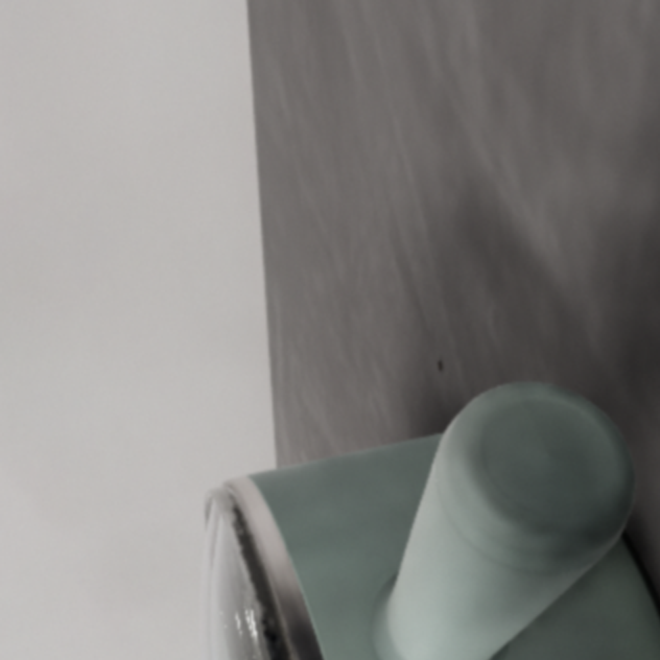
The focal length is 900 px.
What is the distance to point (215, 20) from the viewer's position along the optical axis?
535mm

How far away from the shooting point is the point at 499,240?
0.871 feet

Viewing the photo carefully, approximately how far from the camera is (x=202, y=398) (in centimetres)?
70.7

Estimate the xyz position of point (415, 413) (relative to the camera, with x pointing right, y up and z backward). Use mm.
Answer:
(36, -35, -374)

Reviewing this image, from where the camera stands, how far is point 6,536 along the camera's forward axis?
2.407ft

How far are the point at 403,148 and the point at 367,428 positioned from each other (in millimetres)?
170

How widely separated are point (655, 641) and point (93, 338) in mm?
504

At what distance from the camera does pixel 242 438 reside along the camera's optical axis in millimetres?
748

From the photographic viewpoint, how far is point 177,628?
2.896ft

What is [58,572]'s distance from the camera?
779mm

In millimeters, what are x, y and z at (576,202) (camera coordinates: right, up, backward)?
(61, 31, -220)

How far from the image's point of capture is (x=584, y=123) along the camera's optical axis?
0.21 m

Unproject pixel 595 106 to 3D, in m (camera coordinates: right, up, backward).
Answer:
(0.061, 0.051, -0.205)

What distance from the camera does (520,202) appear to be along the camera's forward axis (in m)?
0.25
